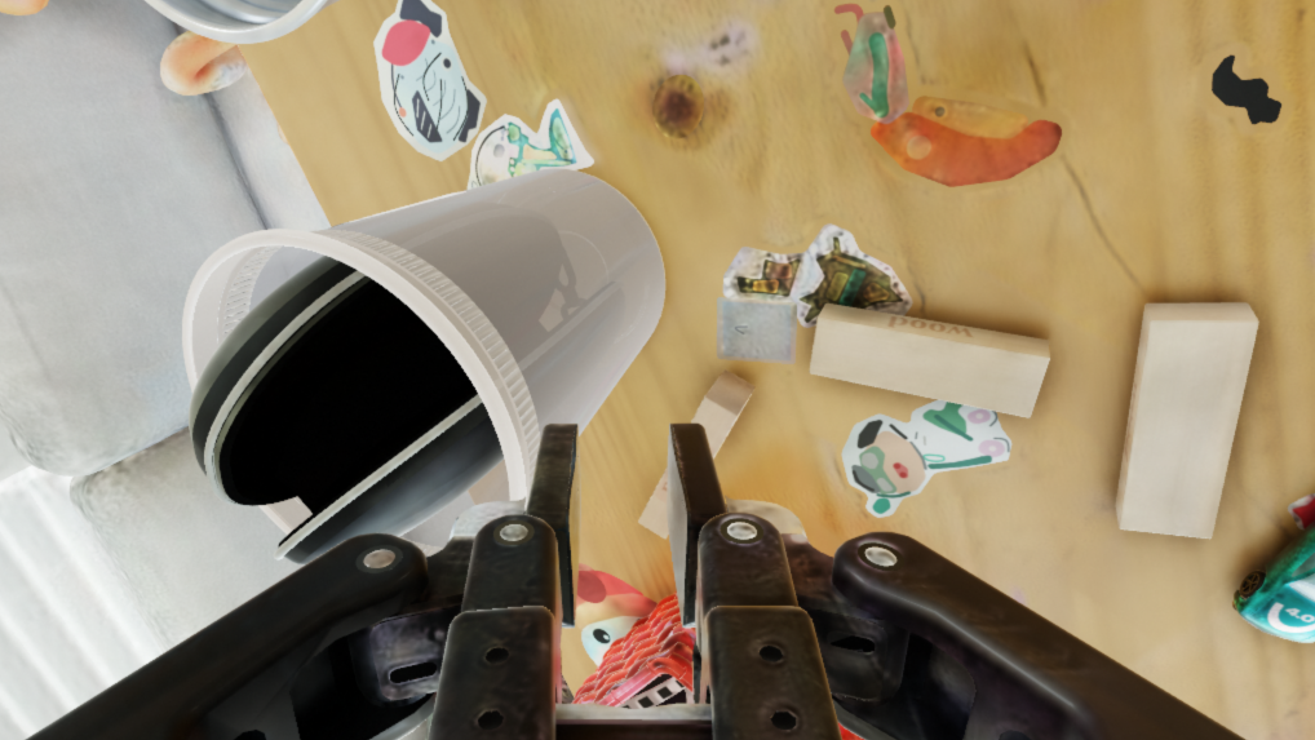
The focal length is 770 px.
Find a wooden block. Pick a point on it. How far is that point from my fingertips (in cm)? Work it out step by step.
Where the fingertips would meet: at (623, 466), depth ≈ 15.6 cm
Wooden block: at (953, 363), depth ≈ 25.6 cm
Forward = object depth − fingertip depth = 25.6 − 15.6 = 10.0 cm
Right of the fingertips ≈ 11.2 cm
Down from the fingertips ≈ -2.7 cm
Distance = √(forward² + right² + down²) = √(10.0² + 11.2² + (-2.7)²) = 15.3 cm
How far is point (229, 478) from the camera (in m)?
0.209
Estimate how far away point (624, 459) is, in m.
0.358
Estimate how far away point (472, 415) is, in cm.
20.9
